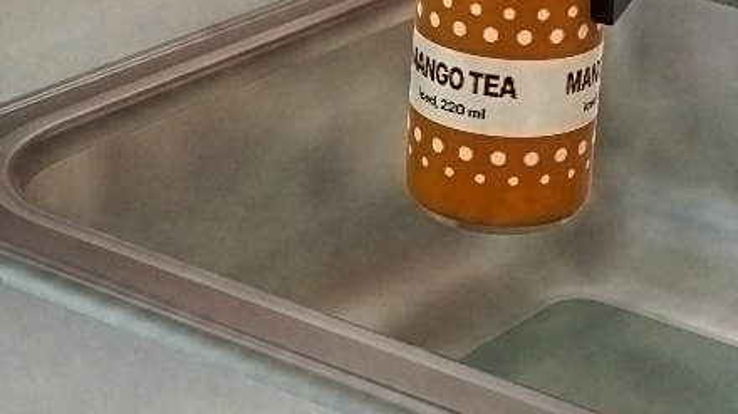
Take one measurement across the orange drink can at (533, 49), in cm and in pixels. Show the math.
Actual size: about 5.7 cm
Edges: (412, 42), (601, 54)
Apparent size = sqrt((601 - 412)^2 + (54 - 42)^2) = 189 px
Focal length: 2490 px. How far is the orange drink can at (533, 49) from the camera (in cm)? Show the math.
Depth = focal length * actual size / apparent size = 2490 * 5.7 / 189 = 75.1 cm
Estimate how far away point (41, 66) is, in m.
0.801
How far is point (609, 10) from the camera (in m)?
0.734
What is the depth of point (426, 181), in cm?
74.8
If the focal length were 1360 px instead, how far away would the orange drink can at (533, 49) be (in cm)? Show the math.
Depth = focal length * actual size / apparent size = 1360 * 5.7 / 189 = 41.0 cm
